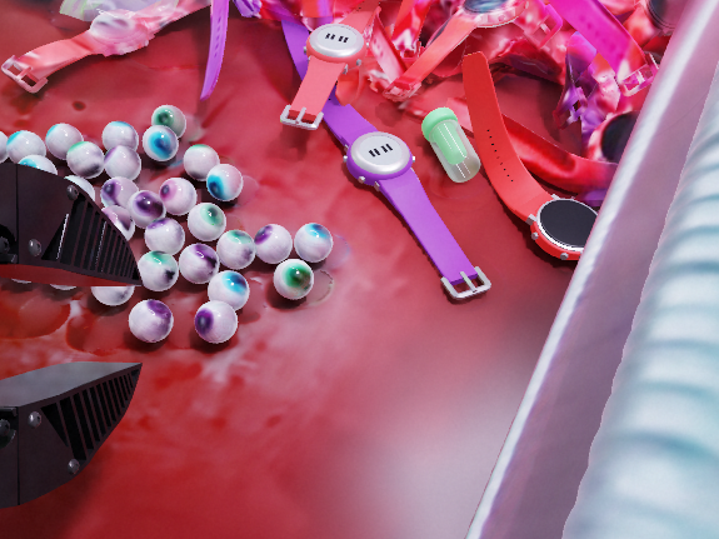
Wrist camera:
quick check: the purple toy watch near x=377, y=159 left or right of the tool tip -> Right.
Where is the point at x=314, y=43 left-right relative to the gripper fingers, and how far? -> Right 5.0 cm.
Determine whether the point at x=549, y=170 is positioned to the right of the gripper in the frame. Write 1 for yes and 0 for no. -> 1
The point at x=665, y=141: how do the jaws need to move on all three axes to get there? -> Right 20.0 cm, up 6.9 cm, forward 5.9 cm.
From the gripper's perspective, how far above or below its aim is the point at x=549, y=170? -> Up 7.8 cm.
How far forward is the purple toy watch near x=377, y=159, measured from the fingertips along where the gripper points? -> 12.3 cm.
Determine the axial distance between the fingertips and the toy eye near x=153, y=317. -> 4.6 cm.
